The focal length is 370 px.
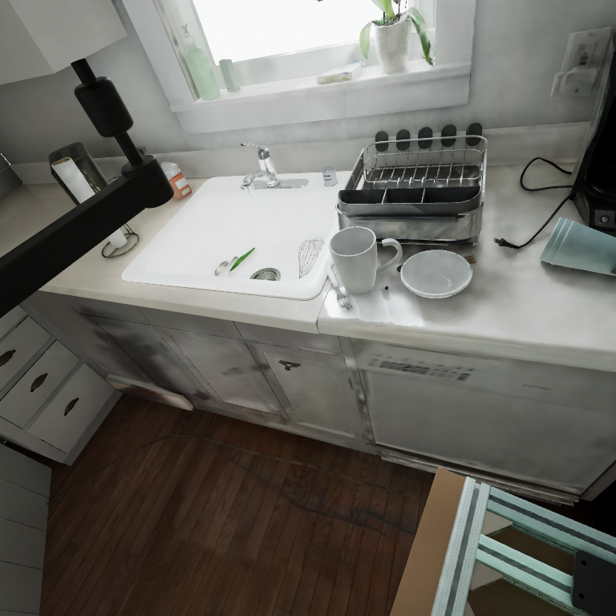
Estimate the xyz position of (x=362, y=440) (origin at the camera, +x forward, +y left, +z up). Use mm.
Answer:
(1324, -195, -479)

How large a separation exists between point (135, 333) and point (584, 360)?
127.1 centimetres

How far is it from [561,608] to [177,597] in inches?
50.95

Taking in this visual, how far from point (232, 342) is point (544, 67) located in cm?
105.8

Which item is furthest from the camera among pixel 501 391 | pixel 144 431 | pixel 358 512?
pixel 144 431

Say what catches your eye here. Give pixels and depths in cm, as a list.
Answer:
- pale blue-green cup (591, 242): 68.1 cm
- white mug (356, 248): 82.0 cm
- white bowl (430, 273): 81.1 cm
- white slab (350, 72): 99.7 cm
- cutlery caddy (442, 197): 77.6 cm
- silver dish rack (403, 232): 81.4 cm

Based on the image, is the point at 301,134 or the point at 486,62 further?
the point at 301,134

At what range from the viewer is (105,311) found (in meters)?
1.227

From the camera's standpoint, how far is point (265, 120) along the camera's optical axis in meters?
1.191

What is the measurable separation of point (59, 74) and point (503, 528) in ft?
6.151

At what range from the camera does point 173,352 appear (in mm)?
1296

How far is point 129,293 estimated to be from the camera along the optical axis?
1.027 meters

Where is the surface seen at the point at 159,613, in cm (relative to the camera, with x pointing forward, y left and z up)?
(128.2, 52.0, -106.9)

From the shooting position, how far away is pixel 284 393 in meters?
1.241

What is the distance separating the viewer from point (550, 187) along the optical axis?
2.916 ft

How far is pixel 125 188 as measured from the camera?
0.337 metres

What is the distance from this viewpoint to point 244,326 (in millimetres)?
988

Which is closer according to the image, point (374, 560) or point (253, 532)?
point (374, 560)
